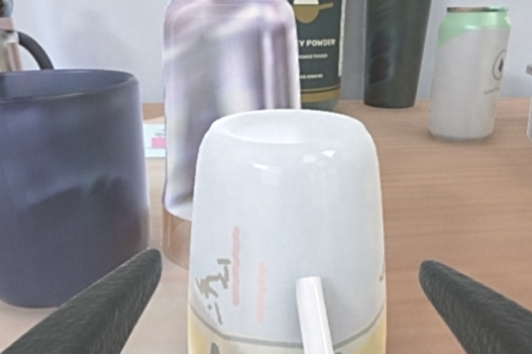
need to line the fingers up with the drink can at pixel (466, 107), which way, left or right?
right
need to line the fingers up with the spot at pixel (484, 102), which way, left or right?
right
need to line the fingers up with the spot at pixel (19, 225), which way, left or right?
left
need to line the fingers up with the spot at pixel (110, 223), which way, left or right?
left
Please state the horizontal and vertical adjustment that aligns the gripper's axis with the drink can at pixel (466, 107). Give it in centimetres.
right by 17.2, then up by 1.5
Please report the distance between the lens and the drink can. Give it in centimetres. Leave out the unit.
41.5
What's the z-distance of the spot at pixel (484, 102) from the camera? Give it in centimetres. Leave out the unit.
41.3
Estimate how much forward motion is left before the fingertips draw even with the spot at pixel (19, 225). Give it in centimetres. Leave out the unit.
2.5
